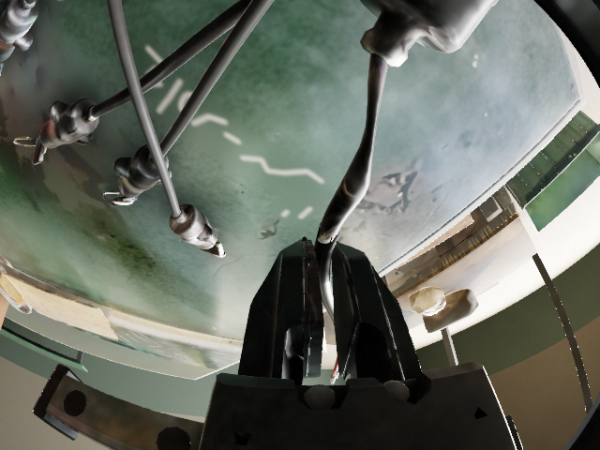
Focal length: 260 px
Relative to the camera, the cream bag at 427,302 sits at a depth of 1509mm.
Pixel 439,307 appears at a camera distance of 1556mm.
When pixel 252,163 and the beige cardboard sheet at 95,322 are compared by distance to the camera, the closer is pixel 252,163.
